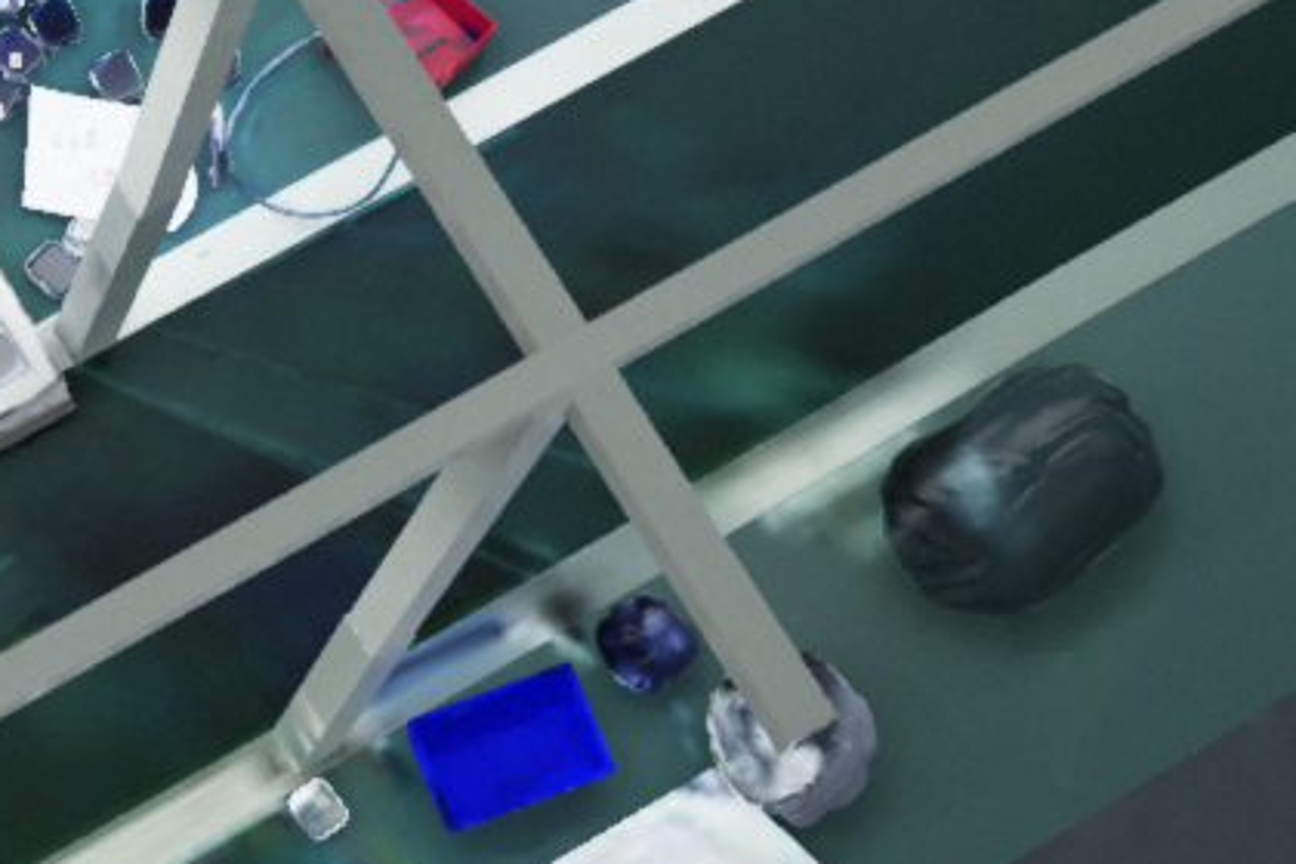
What is the maximum extent of the black bag at (1007, 461)?
1) 0.24 m 2) 0.38 m
1
check: width of the black bag at (1007, 461) < 0.3 m?
1) No 2) Yes
2
Please tell me the depth of the black bag at (1007, 461) as seen from the camera.
1) 4.10 m 2) 8.25 m
1
